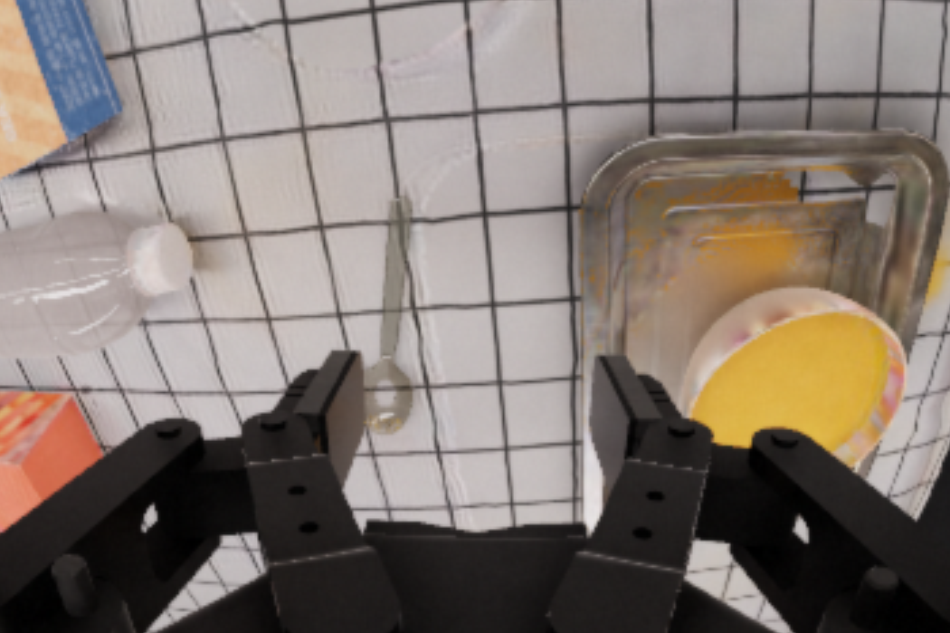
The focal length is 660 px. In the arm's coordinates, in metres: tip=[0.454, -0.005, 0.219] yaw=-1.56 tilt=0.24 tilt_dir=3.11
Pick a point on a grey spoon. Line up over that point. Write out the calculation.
Grey spoon: at (378, 425)
Where the gripper would land: (483, 176)
Error right in the picture: about -0.056 m
Error up in the picture: about -0.139 m
Picture right, in the arm's axes = (cos(yaw), sin(yaw)) = (cos(-1.56), sin(-1.56)) = (0.011, -1.000)
Picture up, in the arm's axes = (-sin(yaw), cos(yaw)) = (1.000, 0.011)
Move = error right * picture right + error up * picture up = -0.056 * (0.011, -1.000) + (-0.139) * (1.000, 0.011) = (-0.140, 0.054) m
Target = tip + move = (0.454, -0.005) + (-0.140, 0.054) = (0.314, 0.049) m
Distance to move = sqrt((-0.140)^2 + 0.054^2) = 0.150 m
Lined up before the move (within 0.02 m)? 0.150 >= 0.02, so no
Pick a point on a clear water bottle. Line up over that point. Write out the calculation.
Clear water bottle: at (6, 294)
Where the gripper would land: (483, 176)
Error right in the picture: about -0.225 m
Error up in the picture: about -0.037 m
Picture right, in the arm's axes = (cos(yaw), sin(yaw)) = (cos(-1.56), sin(-1.56)) = (0.011, -1.000)
Picture up, in the arm's axes = (-sin(yaw), cos(yaw)) = (1.000, 0.011)
Move = error right * picture right + error up * picture up = -0.225 * (0.011, -1.000) + (-0.037) * (1.000, 0.011) = (-0.039, 0.225) m
Target = tip + move = (0.454, -0.005) + (-0.039, 0.225) = (0.415, 0.220) m
Distance to move = sqrt((-0.039)^2 + 0.225^2) = 0.228 m
Lined up before the move (within 0.02 m)? 0.228 >= 0.02, so no
